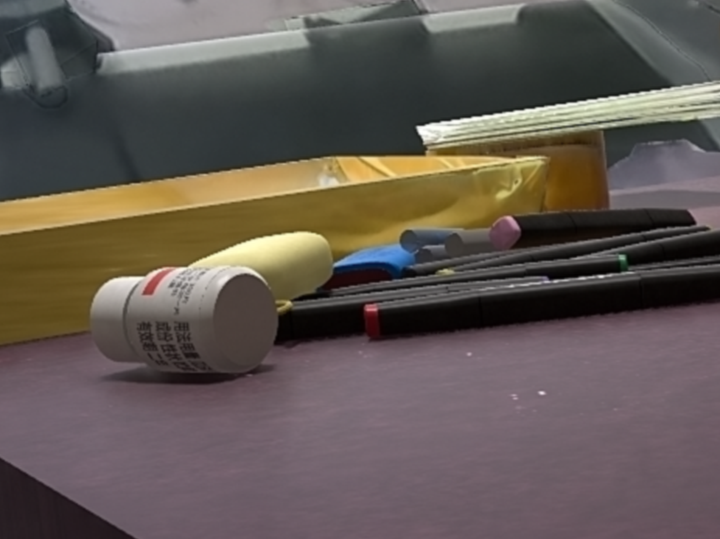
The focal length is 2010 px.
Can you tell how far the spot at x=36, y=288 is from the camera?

84.6 cm

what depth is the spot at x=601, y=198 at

116.6 cm

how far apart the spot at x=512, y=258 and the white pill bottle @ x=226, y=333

17.7 cm

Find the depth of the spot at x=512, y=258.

80.9 cm

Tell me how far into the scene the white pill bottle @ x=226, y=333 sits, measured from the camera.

67.0 cm

